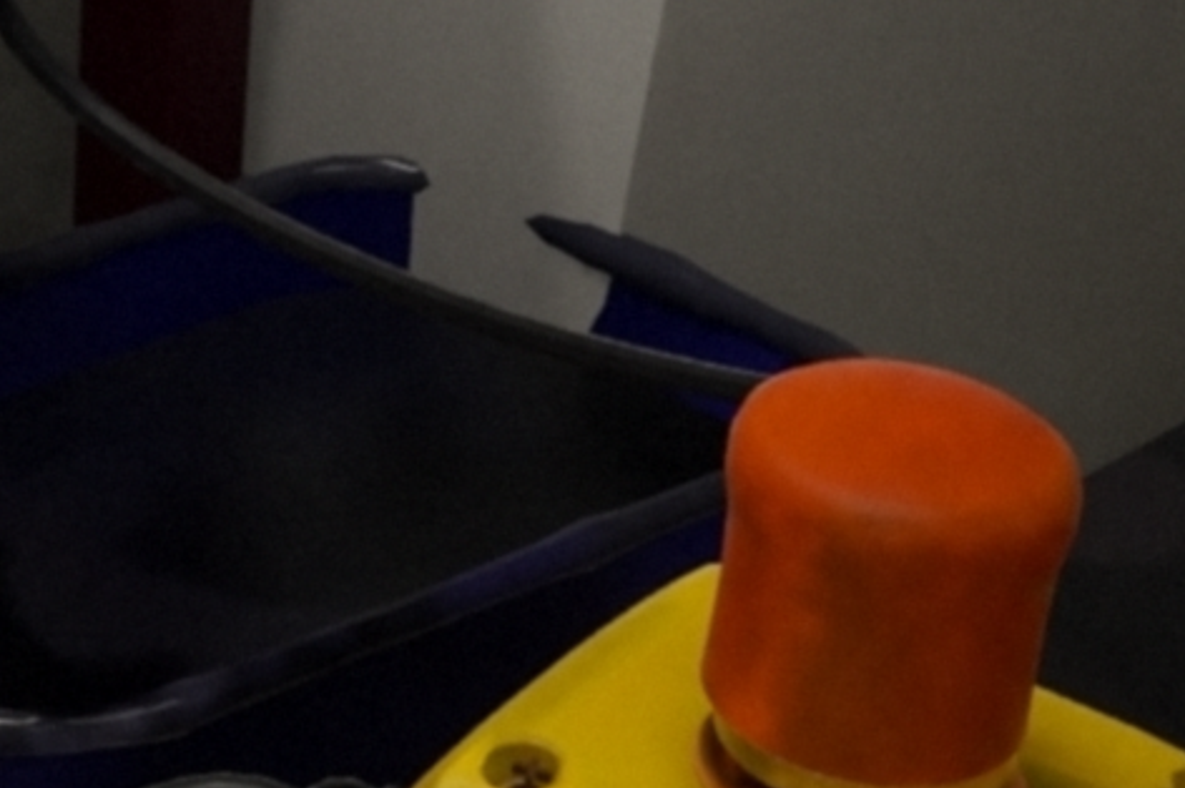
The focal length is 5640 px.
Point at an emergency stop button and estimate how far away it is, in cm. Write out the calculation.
Location: (809, 646)
Edges: (843, 780), (926, 366)
Size in pixels = √((926 - 843)² + (780 - 366)²) = 422 px
True size ≈ 4.5 cm
Depth = focal length × true size / size in pixels = 5640 × 4.5 / 422 = 60.1 cm
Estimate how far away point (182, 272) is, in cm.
192.6
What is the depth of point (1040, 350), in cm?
220.8
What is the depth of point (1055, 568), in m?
0.58
